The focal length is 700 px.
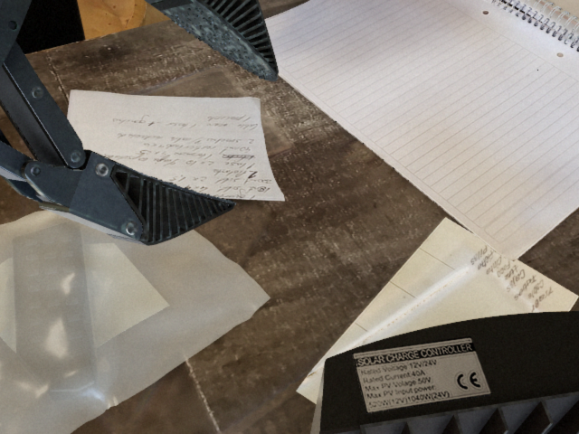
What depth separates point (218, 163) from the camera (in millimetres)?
494

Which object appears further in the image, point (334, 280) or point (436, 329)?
point (334, 280)

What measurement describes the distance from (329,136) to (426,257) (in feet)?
0.411

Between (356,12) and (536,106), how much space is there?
0.178 m

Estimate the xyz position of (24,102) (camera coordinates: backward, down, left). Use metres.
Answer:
(-0.241, -0.039, 0.091)

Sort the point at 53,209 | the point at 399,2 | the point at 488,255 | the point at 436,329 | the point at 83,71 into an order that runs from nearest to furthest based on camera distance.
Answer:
the point at 53,209 → the point at 436,329 → the point at 488,255 → the point at 83,71 → the point at 399,2

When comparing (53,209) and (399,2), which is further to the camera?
(399,2)

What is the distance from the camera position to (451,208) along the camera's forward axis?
48.1 cm

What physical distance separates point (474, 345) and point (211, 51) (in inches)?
14.59

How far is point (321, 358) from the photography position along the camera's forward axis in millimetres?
408

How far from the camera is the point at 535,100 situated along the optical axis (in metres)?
0.556

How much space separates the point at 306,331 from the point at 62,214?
19.1 cm

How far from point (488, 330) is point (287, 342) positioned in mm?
144

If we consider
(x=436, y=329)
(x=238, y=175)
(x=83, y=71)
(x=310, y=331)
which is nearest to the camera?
(x=436, y=329)

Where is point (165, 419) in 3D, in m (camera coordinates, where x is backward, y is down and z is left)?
(-0.381, 0.110, 0.068)

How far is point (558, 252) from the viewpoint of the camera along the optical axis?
0.465 m

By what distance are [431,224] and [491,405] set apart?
209 mm

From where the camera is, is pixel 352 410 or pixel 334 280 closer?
pixel 352 410

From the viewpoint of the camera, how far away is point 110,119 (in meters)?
0.502

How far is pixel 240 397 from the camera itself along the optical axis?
1.282 ft

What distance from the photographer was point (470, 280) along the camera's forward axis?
445mm

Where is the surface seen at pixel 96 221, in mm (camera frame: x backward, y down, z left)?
(-259, 2, 71)

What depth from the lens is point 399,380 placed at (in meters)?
0.284
